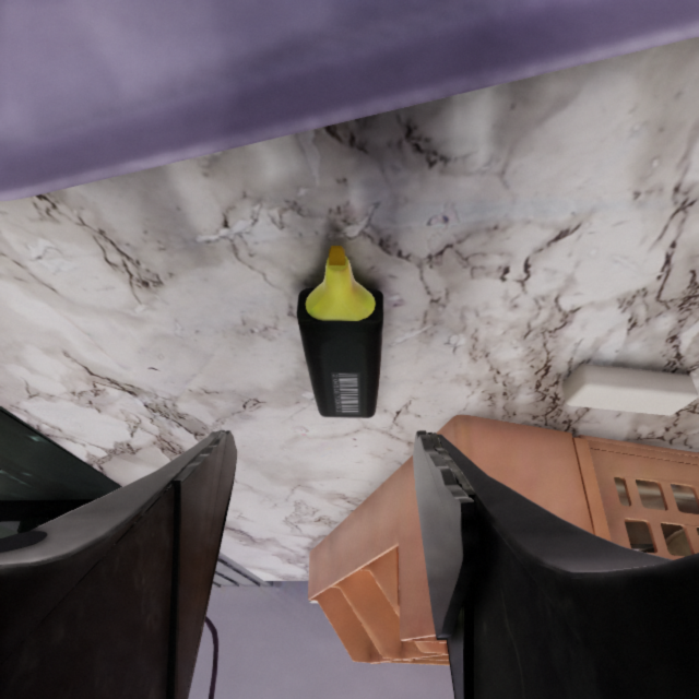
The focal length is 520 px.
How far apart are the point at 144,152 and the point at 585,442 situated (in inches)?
9.19

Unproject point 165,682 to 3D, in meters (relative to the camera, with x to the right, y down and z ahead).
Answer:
(-0.036, 0.064, 0.102)

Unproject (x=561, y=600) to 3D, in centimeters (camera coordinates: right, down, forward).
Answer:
(2.4, 2.9, 6.0)

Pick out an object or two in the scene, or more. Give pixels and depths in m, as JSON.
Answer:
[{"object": "white eraser", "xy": [661, 387], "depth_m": 0.204}]

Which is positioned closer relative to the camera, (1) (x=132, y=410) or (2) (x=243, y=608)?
(1) (x=132, y=410)

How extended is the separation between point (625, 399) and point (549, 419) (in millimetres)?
48

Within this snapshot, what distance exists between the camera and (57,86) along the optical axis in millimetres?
113

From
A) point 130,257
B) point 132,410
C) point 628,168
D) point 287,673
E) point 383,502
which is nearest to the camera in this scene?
point 628,168

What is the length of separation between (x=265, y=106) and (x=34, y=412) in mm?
219

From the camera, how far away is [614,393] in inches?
8.01

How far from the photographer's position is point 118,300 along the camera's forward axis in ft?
0.591

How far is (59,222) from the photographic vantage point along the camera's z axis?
15.0cm

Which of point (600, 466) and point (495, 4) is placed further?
point (600, 466)

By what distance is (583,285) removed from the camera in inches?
6.61

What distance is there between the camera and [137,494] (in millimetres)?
95

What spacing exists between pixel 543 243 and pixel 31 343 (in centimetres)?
19.0

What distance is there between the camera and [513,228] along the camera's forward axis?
14.8 centimetres

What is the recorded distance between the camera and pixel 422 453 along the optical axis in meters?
0.133
